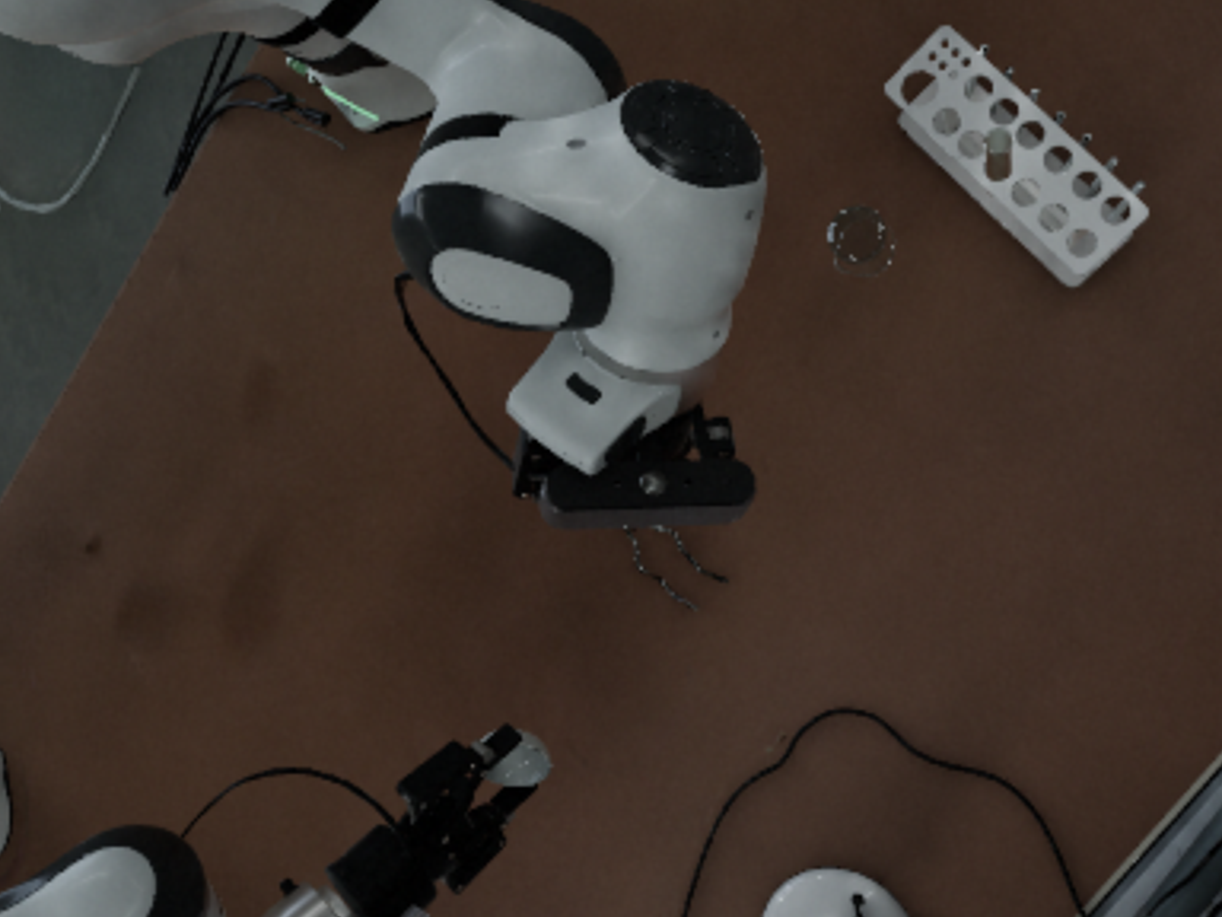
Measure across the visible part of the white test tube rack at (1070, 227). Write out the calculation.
Real size ≈ 21.9 cm
Edge pixels: (917, 54), (1119, 248)
Size in the image = √((1119 − 917)² + (248 − 54)²) = 280 px
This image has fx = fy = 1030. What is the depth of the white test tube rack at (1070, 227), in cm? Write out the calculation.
Depth = focal length × real size ÷ size in the image = 1030 × 21.9 ÷ 280 = 80.6 cm
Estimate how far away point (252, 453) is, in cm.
113.3
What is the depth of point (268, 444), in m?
1.127
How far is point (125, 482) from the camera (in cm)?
118.7
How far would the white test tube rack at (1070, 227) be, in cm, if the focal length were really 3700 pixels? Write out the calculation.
Depth = focal length × real size ÷ size in the image = 3700 × 21.9 ÷ 280 = 289.4 cm
